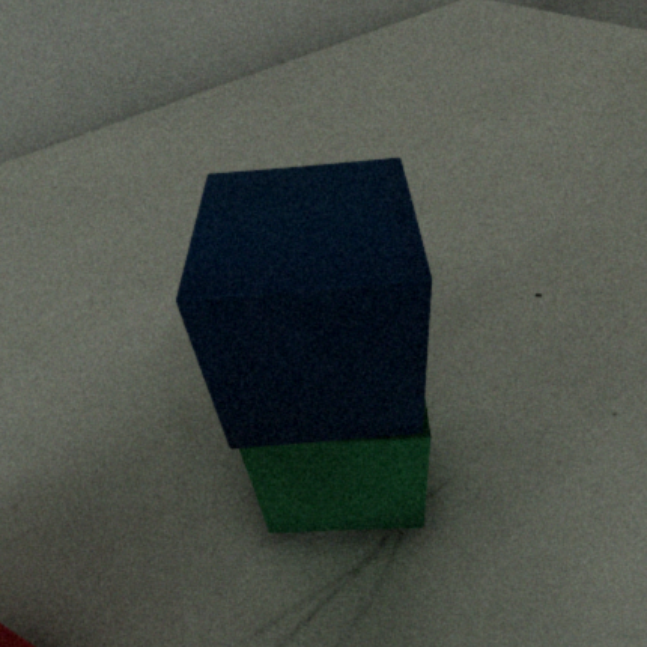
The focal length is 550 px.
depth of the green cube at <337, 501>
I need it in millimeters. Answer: About 161mm from the camera.
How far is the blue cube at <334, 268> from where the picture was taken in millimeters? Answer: Its depth is about 110mm.
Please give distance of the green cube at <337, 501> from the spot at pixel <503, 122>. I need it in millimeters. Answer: About 310mm.
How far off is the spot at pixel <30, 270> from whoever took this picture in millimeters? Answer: Close to 297mm.
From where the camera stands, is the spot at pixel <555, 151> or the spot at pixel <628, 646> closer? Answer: The spot at pixel <628, 646> is closer.
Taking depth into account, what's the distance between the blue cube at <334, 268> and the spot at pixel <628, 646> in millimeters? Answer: 130mm or so.
